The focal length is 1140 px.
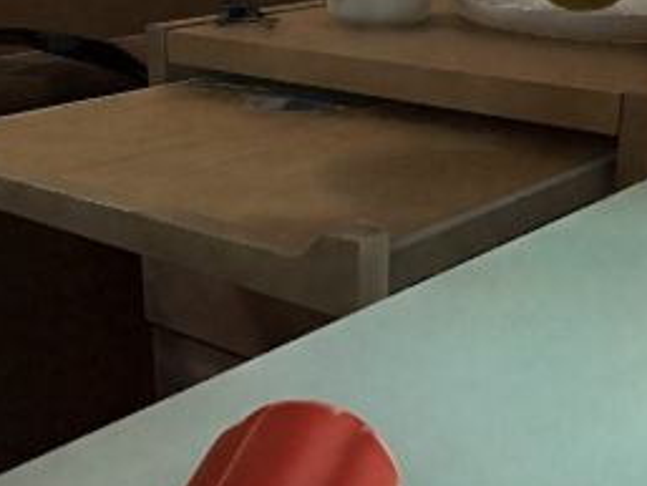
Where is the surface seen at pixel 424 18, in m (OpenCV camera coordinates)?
(0.075, -0.167, 0.869)

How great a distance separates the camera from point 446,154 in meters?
0.639

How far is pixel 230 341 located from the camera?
0.834 m

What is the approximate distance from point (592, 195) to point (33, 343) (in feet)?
1.634

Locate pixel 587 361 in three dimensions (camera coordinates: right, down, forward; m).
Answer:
(0.054, 0.024, 0.230)

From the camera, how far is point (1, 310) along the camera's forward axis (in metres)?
0.888

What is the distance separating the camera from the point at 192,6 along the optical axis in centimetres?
144.1

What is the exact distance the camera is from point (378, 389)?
217mm

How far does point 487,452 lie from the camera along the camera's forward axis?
194 millimetres

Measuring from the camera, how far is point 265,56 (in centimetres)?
77.2

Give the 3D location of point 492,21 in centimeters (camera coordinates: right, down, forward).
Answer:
(11.8, -15.4, 81.1)

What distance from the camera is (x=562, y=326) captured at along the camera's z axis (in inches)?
9.74

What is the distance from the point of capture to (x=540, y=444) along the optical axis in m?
0.197
